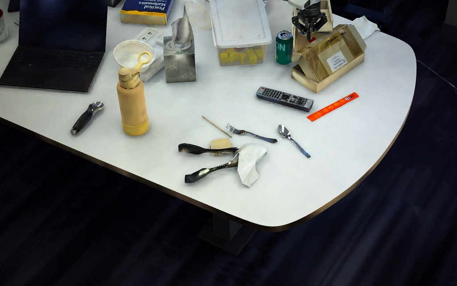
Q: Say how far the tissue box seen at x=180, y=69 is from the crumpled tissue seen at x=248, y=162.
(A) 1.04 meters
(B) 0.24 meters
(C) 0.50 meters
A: C
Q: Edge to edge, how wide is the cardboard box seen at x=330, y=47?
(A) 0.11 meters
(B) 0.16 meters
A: B
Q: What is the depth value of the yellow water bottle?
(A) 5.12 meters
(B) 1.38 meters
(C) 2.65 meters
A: C
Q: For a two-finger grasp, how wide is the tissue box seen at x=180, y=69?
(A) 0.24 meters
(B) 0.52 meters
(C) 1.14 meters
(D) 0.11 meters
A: D
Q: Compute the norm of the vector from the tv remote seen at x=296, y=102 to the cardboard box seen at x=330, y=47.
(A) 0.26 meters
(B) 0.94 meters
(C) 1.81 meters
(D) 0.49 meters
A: A
